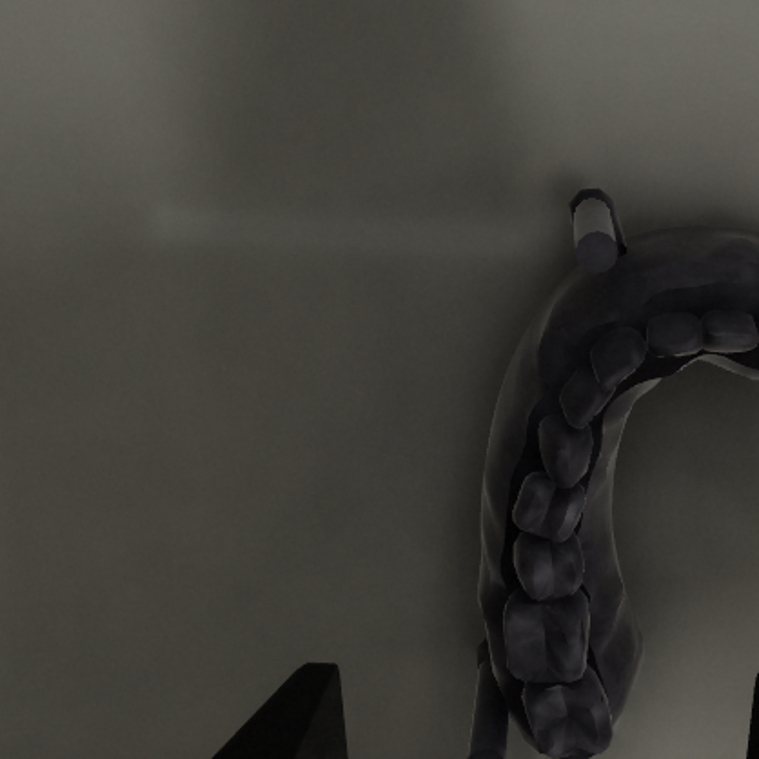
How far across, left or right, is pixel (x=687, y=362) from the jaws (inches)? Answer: From here, 0.6 inches right.
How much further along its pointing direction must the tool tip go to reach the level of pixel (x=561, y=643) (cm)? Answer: 3.2 centimetres in the pointing direction.
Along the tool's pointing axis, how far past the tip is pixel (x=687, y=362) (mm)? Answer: Approximately 44 millimetres.
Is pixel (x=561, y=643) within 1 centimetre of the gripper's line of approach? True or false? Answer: False.
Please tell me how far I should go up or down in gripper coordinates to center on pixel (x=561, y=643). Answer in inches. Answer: You'd move 0.8 inches down.
